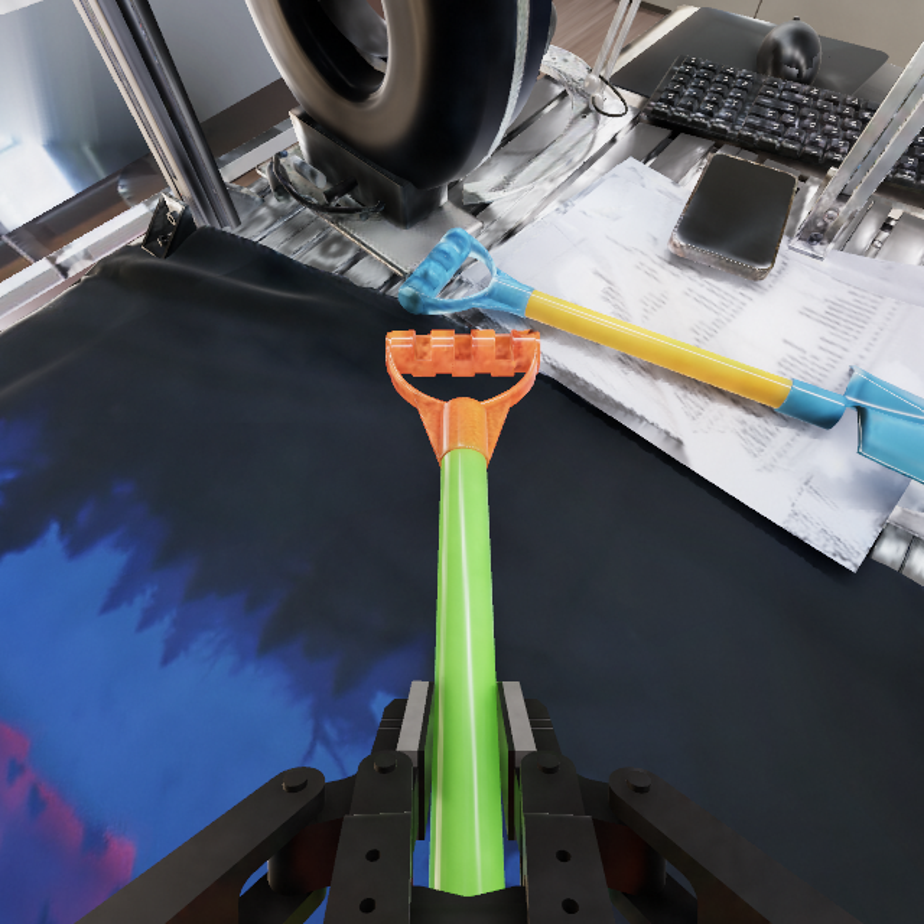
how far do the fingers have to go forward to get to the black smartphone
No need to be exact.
27 centimeters
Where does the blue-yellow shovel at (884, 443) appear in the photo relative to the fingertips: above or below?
Above
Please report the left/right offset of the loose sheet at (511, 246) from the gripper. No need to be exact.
Right by 4 centimeters
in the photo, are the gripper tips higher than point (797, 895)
Yes
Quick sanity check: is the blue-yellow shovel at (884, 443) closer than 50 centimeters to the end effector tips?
Yes
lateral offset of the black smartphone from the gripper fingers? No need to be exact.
Right by 22 centimeters
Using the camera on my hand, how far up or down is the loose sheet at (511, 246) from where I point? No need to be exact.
Up by 23 centimeters
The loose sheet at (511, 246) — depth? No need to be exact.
42 centimeters
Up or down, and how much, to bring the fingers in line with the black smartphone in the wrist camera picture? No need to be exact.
Up by 24 centimeters
